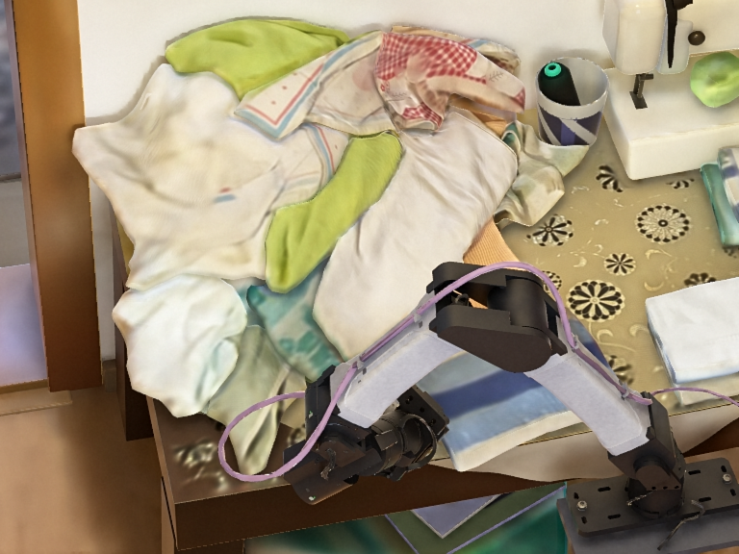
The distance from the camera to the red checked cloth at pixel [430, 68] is ten feet.
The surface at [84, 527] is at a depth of eleven feet.
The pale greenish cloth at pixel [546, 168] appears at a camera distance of ten feet.
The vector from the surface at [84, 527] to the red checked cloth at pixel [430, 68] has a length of three feet.
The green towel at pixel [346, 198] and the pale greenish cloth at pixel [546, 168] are one foot apart.
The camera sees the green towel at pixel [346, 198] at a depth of nine feet.
